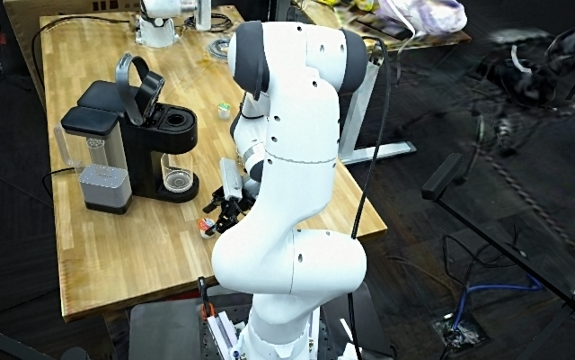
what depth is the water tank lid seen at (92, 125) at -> 1.08m
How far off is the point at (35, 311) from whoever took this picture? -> 1.81m
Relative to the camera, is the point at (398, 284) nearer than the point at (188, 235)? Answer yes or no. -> no
